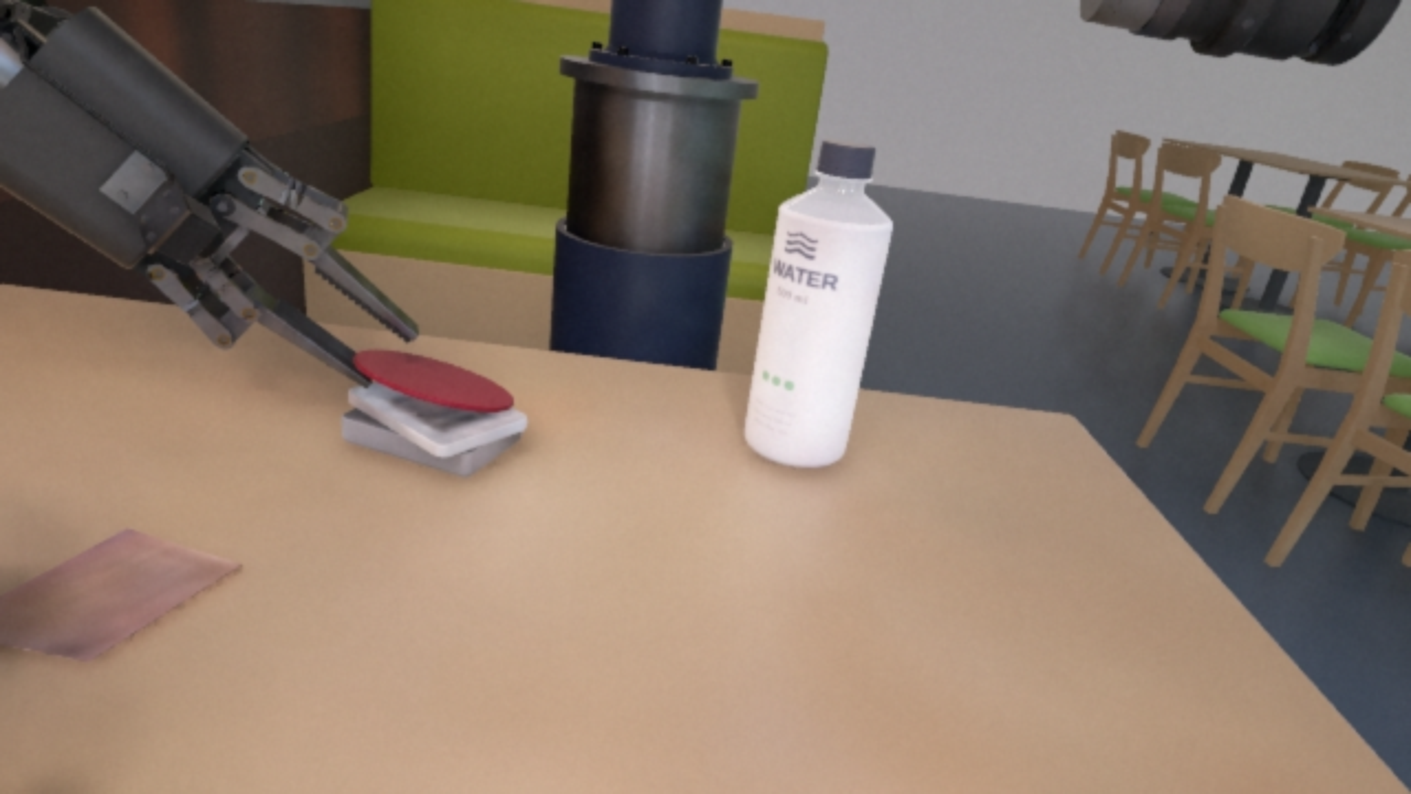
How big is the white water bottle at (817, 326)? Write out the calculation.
Physical size ~ 17.2 cm
Opposite edges: (795, 467), (841, 179)
Size in the image = sqrt((841 - 795)**2 + (467 - 179)**2) = 292 px
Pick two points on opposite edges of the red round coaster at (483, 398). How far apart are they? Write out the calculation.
Physical size ~ 9.1 cm
Opposite edges: (352, 357), (513, 403)
Size in the image = sqrt((513 - 352)**2 + (403 - 357)**2) = 167 px
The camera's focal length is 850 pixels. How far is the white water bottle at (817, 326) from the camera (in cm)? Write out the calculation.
Depth = focal length * physical size / size in the image = 850 * 17.2 / 292 = 50.1 cm
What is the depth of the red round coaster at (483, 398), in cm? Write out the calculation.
Depth = focal length * physical size / size in the image = 850 * 9.1 / 167 = 46.3 cm
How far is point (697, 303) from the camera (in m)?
0.82
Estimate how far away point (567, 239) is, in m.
0.81
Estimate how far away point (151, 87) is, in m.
0.39
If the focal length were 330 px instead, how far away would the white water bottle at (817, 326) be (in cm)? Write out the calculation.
Depth = focal length * physical size / size in the image = 330 * 17.2 / 292 = 19.4 cm
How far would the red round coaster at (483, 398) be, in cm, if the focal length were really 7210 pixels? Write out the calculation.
Depth = focal length * physical size / size in the image = 7210 * 9.1 / 167 = 392.9 cm
